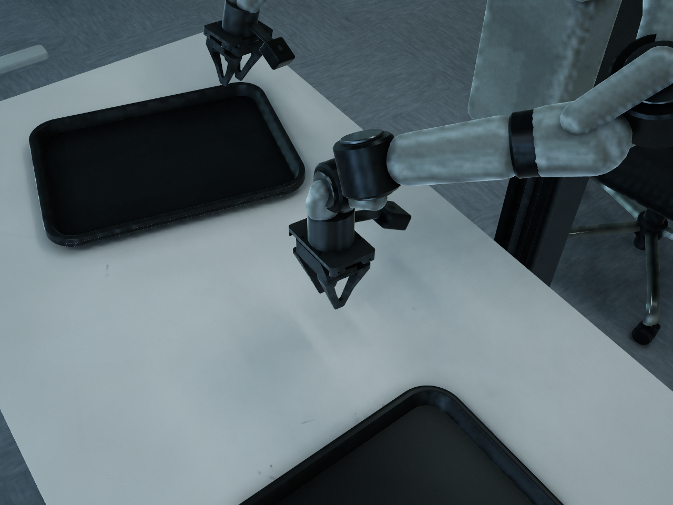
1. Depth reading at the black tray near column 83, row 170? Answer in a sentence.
The z-distance from the camera to the black tray near column 83, row 170 is 122.4 cm.
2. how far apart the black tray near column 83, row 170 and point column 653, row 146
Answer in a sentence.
Point column 653, row 146 lies at a distance from the black tray near column 83, row 170 of about 89.2 cm.
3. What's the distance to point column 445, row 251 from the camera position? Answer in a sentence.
The distance from the camera to point column 445, row 251 is 113.1 cm.
